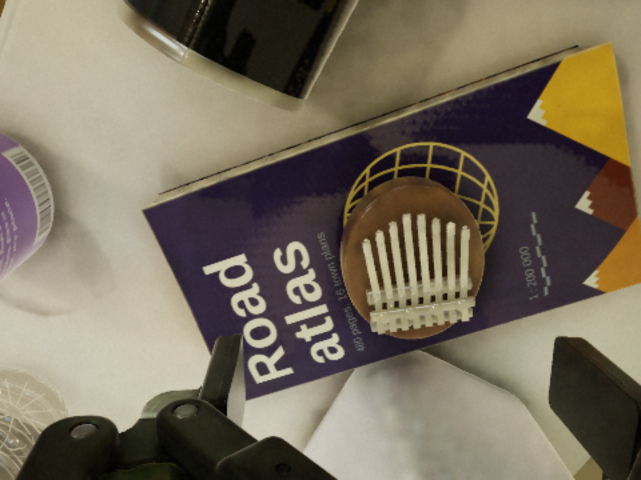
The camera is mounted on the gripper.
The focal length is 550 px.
1. Estimate the distance that separates the surface at (425, 420) and the surface at (116, 311).
Just about 0.154m.
2. Estimate the distance that separates the surface at (83, 75) and the surface at (606, 271).
Just about 0.237m.
3. Estimate the distance that separates the surface at (490, 160) and the surface at (632, 110).
Just about 0.076m.
